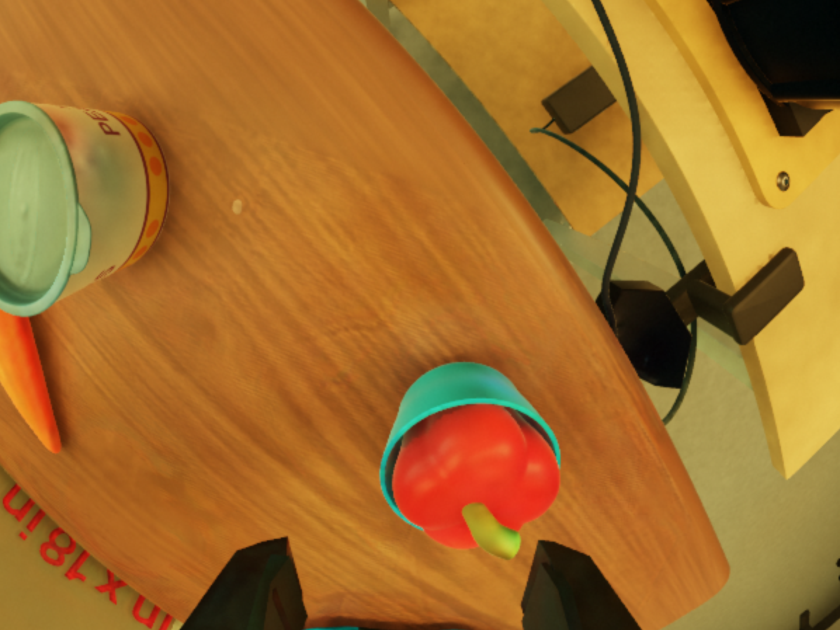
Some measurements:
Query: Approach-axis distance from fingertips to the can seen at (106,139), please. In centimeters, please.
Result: Close to 5 cm.
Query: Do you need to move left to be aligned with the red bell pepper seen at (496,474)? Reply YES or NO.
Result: NO
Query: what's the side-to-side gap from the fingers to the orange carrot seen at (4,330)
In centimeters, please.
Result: Looks like 18 cm to the left.
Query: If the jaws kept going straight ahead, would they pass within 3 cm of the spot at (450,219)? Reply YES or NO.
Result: NO
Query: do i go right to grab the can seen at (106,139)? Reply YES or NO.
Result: NO
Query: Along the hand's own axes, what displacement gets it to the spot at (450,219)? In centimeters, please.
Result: Go 1 cm to the right, 6 cm up and 9 cm forward.
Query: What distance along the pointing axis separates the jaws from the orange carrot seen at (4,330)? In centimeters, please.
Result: Approximately 6 cm.
